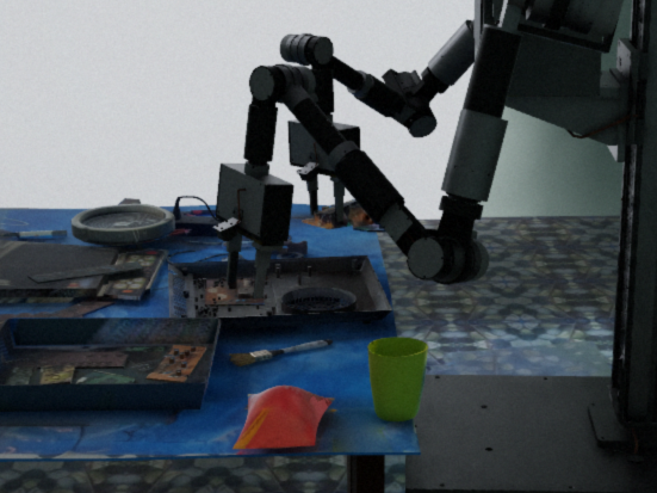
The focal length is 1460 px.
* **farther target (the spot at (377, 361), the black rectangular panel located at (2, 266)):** black rectangular panel located at (2, 266)
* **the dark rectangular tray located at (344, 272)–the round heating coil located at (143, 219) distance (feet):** 1.6
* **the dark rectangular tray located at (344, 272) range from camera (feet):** 8.7
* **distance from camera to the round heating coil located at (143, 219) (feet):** 9.5
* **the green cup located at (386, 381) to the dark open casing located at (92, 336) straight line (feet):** 1.8
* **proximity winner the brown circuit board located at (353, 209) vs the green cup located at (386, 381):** green cup
